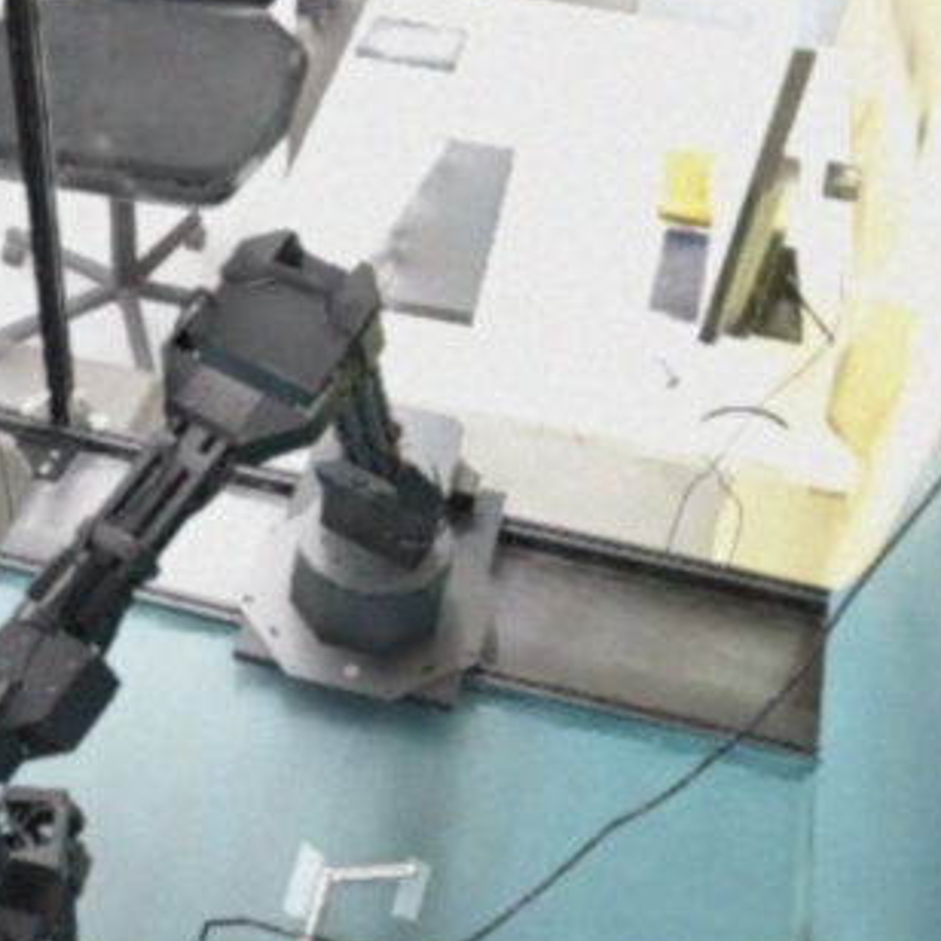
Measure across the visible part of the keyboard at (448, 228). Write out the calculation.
Real size ≈ 12.4 cm
Edge pixels: (388, 214), (494, 240)
Size in pixels = √((494 − 388)² + (240 − 214)²) = 109 px
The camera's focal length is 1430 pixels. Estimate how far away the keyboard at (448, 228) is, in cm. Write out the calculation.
Depth = focal length × real size ÷ size in pixels = 1430 × 12.4 ÷ 109 = 162.7 cm
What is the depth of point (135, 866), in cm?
103.6
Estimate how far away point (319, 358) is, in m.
0.784
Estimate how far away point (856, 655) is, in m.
1.167
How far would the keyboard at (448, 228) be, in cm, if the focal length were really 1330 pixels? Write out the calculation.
Depth = focal length × real size ÷ size in pixels = 1330 × 12.4 ÷ 109 = 151.3 cm
